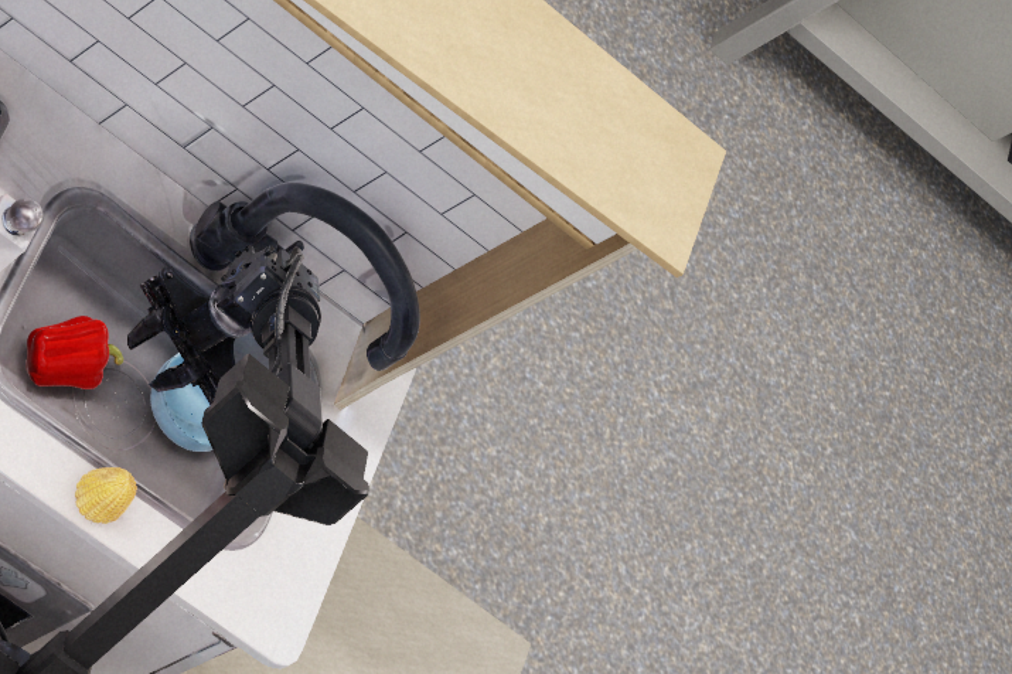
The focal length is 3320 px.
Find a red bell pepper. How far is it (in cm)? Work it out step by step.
Pixel: (60, 358)
Endpoints: (74, 317), (74, 386)
Apparent size = 386 - 317 = 69 px
True size ≈ 5.1 cm
Distance from the camera = focal length × true size / apparent size = 3320 × 5.1 / 69 = 245.4 cm
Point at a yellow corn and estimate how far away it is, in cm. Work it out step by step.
Pixel: (118, 489)
Endpoints: (75, 495), (134, 495)
Apparent size = 134 - 75 = 59 px
True size ≈ 4.4 cm
Distance from the camera = focal length × true size / apparent size = 3320 × 4.4 / 59 = 247.6 cm
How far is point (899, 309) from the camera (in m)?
3.82
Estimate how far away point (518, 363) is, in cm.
342.4
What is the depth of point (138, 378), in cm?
249.5
